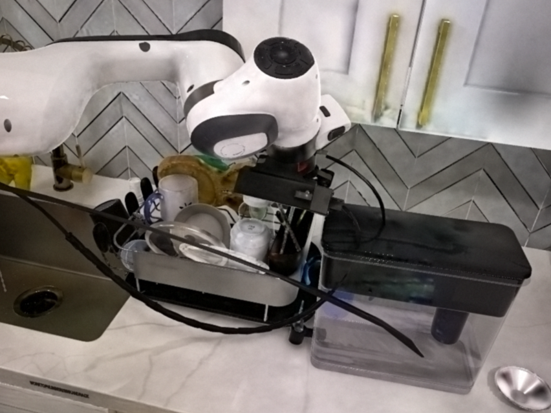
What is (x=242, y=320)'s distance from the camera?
86.8 cm

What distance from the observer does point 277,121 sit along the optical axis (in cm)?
57.6

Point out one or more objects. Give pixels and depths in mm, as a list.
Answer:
- dish rack [268,293]: 800 mm
- silver metal container [539,396]: 740 mm

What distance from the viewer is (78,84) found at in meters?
0.507

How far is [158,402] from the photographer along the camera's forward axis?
709mm

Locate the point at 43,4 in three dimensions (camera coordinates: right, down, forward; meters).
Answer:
(-0.556, -0.483, 1.099)

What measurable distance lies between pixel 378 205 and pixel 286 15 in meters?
0.612

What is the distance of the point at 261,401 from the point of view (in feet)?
2.375

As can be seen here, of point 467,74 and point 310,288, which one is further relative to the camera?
point 467,74

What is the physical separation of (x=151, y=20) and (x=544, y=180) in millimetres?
971

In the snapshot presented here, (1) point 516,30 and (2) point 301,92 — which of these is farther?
(1) point 516,30

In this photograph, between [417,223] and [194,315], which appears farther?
[194,315]

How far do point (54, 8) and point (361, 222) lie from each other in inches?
36.01

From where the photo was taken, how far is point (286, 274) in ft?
2.630

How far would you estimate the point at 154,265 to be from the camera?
0.821 m

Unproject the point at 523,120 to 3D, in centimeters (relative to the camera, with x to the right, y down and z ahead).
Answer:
(37.0, -12.8, 68.9)

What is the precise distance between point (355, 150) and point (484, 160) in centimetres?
29.3

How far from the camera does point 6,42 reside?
0.986m
